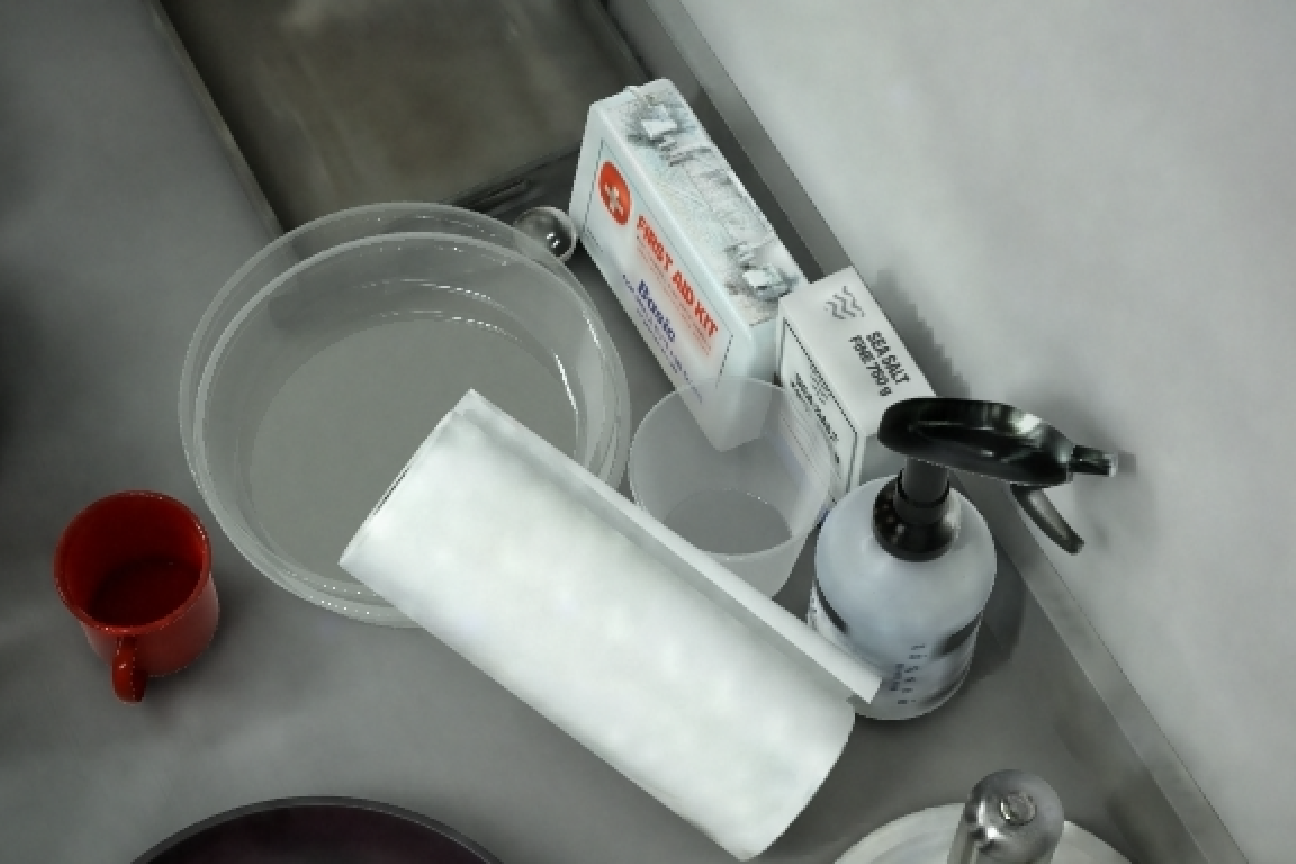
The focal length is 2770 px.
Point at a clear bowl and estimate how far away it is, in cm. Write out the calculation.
Position in the image: (291, 491)
Opposite edges: (202, 498), (573, 275)
Size in pixels = sqrt((573 - 202)^2 + (498 - 275)^2) = 433 px
Actual size ≈ 26.1 cm
Distance from the camera = focal length * actual size / size in pixels = 2770 * 26.1 / 433 = 167.0 cm
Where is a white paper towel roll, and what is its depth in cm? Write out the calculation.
Position in the image: (622, 660)
Opposite edges: (402, 470), (825, 780)
Size in pixels = sqrt((825 - 402)^2 + (780 - 470)^2) = 524 px
Actual size ≈ 28.4 cm
Distance from the camera = focal length * actual size / size in pixels = 2770 * 28.4 / 524 = 150.1 cm
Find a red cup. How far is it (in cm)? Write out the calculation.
Position in the image: (120, 559)
Opposite edges: (98, 502), (189, 663)
Size in pixels = sqrt((189 - 98)^2 + (663 - 502)^2) = 185 px
Actual size ≈ 11.0 cm
Distance from the camera = focal length * actual size / size in pixels = 2770 * 11.0 / 185 = 164.7 cm
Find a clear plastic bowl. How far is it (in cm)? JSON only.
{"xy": [433, 255], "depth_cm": 171.5}
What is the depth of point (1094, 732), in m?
1.557
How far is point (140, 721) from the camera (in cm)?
163.0
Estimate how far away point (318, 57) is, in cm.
184.2
